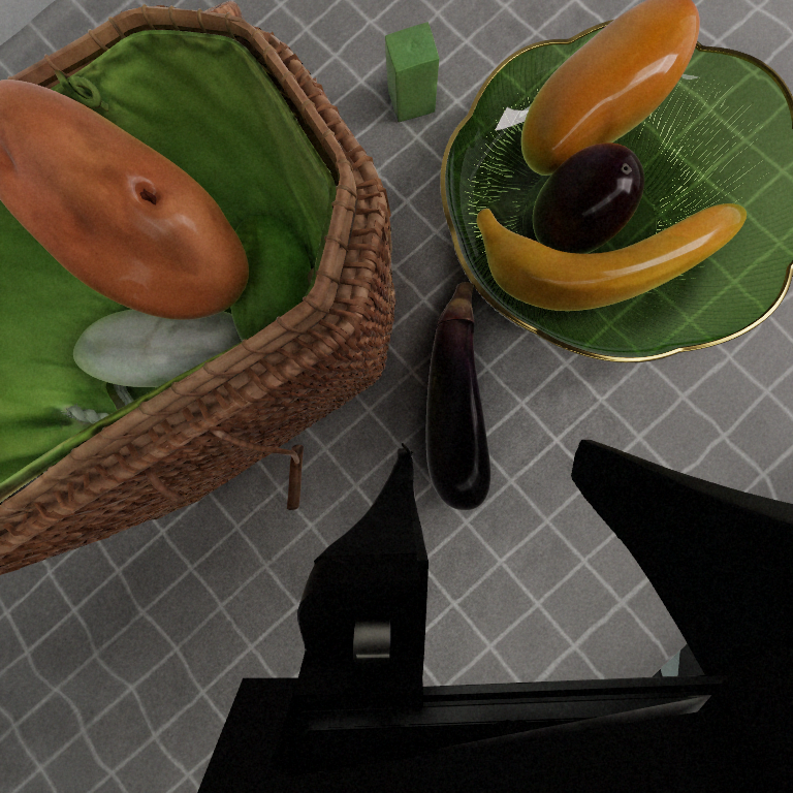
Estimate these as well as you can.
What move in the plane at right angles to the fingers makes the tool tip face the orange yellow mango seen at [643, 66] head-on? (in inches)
Right: 4.2 inches / up: 7.9 inches
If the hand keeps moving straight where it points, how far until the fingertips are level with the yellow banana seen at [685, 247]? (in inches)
Around 3.5 inches
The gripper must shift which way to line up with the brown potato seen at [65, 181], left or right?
Left
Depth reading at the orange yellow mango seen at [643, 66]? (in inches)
Around 6.1 inches
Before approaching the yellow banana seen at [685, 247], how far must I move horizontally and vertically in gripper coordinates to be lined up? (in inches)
Right: 5.7 inches / up: 4.0 inches
